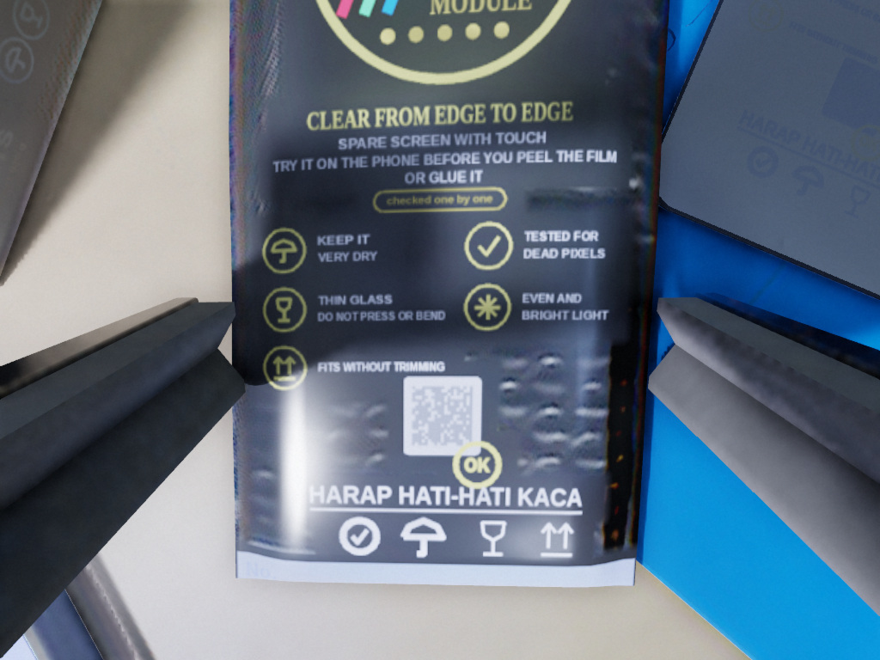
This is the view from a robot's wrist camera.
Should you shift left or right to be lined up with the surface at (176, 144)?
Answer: left
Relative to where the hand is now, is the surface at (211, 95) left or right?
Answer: left
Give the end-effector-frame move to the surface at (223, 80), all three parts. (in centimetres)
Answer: left: 5.0 cm; up: 5.4 cm; forward: 1.0 cm
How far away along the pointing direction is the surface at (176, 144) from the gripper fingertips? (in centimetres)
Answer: about 0.7 cm
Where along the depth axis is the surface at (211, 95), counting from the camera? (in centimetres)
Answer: about 11.3 cm
